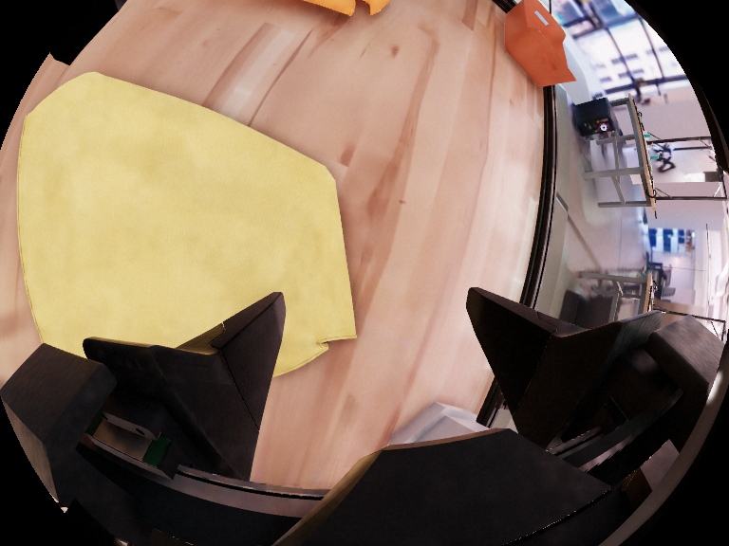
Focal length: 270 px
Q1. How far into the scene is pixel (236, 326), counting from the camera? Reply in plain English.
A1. Estimated at 2.9 inches.

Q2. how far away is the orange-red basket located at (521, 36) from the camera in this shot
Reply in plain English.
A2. The depth is 9.3 inches.

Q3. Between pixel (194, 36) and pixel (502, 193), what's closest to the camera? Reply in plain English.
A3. The closer one is pixel (194, 36).

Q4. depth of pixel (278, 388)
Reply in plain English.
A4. 7.5 inches from the camera.

